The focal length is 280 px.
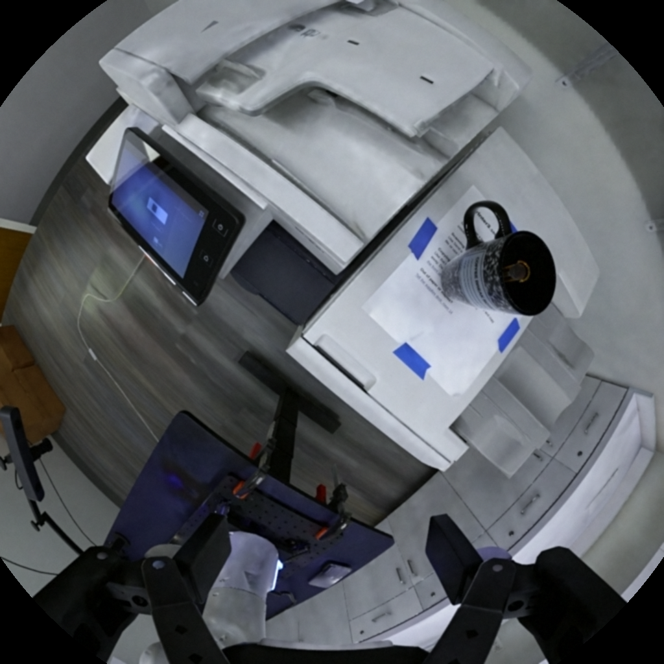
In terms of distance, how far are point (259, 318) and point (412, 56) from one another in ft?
4.119

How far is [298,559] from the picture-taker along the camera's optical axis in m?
0.512

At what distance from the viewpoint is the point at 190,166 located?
338 mm

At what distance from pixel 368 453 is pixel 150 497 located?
1224 millimetres

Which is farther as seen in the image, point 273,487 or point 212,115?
point 273,487

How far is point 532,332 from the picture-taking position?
1.553ft

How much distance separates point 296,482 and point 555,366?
1471mm

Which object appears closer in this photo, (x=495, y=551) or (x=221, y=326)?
(x=495, y=551)

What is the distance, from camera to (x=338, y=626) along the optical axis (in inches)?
35.34

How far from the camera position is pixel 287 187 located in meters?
0.293

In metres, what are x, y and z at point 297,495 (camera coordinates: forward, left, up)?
(0.499, 0.070, -0.336)

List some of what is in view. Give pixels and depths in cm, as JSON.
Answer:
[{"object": "office machine", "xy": [297, 97], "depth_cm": 30.1}, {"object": "black patterned mug", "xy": [474, 285], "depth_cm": 26.9}, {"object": "flat rounded rectangle", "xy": [325, 576], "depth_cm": 52.7}, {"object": "golden-yellow rod", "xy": [522, 269], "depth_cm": 19.3}, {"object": "drawer", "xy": [594, 412], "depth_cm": 80.8}]

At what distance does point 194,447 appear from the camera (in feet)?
1.541

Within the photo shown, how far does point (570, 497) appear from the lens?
2.187ft

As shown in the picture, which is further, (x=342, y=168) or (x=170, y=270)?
(x=170, y=270)

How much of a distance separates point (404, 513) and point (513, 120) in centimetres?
186.1

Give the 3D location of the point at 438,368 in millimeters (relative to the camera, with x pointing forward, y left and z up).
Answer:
(393, -159, -55)

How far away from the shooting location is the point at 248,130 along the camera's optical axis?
30.2 centimetres
